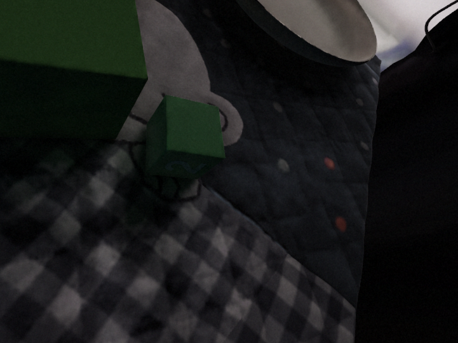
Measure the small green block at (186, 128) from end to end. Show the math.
Actual size ≈ 3.9 cm
Edges: (182, 177), (190, 100)
Size in pixels = √((190 - 182)² + (177 - 100)²) = 77 px
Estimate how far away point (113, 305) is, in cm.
10.8
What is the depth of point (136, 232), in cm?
12.5
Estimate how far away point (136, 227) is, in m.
0.126
